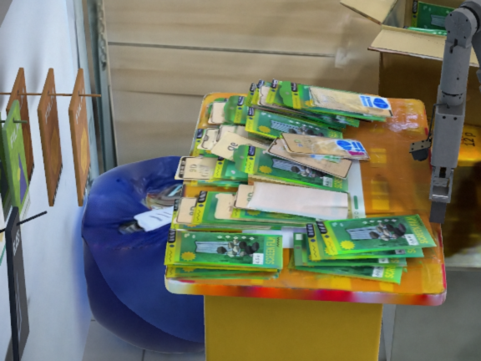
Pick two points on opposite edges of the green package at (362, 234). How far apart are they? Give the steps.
Real span: about 18.6 cm
Endpoints: (322, 238), (427, 230)
Span in pixels = sqrt((427 - 322)^2 + (238 - 230)^2) = 105 px
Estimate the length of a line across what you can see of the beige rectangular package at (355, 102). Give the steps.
Real span: about 16.6 cm
Endpoints: (310, 95), (391, 108)
Span in pixels = sqrt((391 - 310)^2 + (108 - 95)^2) = 82 px
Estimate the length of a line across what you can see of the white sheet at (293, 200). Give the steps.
Real span: about 17.1 cm
Endpoints: (252, 194), (348, 208)
Span in pixels = sqrt((348 - 252)^2 + (208 - 194)^2) = 97 px
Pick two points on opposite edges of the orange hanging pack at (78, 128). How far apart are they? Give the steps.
Real span: about 20.1 cm
Endpoints: (75, 81), (84, 198)
Span in pixels = sqrt((84 - 75)^2 + (198 - 81)^2) = 117 px
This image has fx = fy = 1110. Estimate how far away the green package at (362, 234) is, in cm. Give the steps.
Distance = focal length * real span / span in pixels = 1110 * 18.6 / 105 = 196.6 cm
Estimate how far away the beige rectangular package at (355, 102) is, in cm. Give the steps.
Distance = focal length * real span / span in pixels = 1110 * 16.6 / 82 = 224.7 cm
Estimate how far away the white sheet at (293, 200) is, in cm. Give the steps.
Distance = focal length * real span / span in pixels = 1110 * 17.1 / 97 = 195.7 cm
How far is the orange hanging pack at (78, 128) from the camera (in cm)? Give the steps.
Distance = focal length * real span / span in pixels = 1110 * 20.1 / 117 = 190.7 cm
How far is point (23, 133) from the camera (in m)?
1.83
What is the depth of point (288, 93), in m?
2.16
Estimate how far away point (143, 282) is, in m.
2.81
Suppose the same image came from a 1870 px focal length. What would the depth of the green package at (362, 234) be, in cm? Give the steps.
Distance = focal length * real span / span in pixels = 1870 * 18.6 / 105 = 331.3 cm
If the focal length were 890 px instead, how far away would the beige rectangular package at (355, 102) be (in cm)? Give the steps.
Distance = focal length * real span / span in pixels = 890 * 16.6 / 82 = 180.2 cm
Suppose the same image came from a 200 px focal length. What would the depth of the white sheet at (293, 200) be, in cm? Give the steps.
Distance = focal length * real span / span in pixels = 200 * 17.1 / 97 = 35.3 cm
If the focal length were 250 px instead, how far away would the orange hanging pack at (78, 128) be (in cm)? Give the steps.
Distance = focal length * real span / span in pixels = 250 * 20.1 / 117 = 42.9 cm
